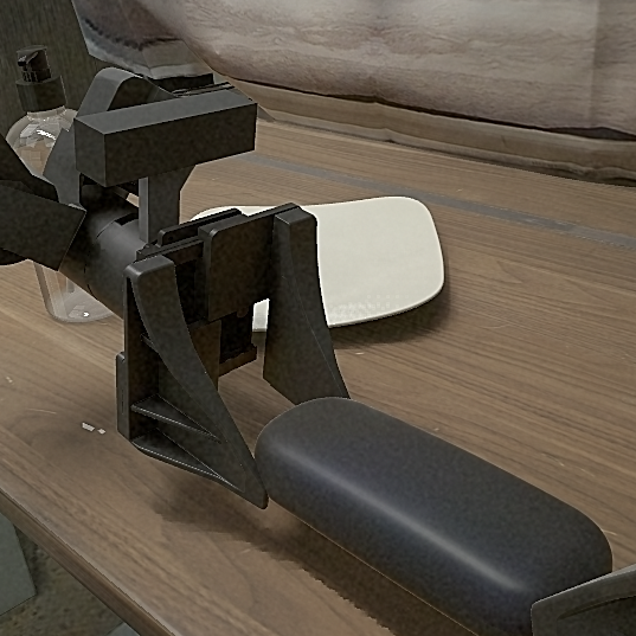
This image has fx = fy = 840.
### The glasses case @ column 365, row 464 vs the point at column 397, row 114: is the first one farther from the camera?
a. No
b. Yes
a

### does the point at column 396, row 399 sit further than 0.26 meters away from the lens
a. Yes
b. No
a

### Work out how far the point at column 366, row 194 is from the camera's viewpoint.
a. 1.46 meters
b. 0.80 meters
b

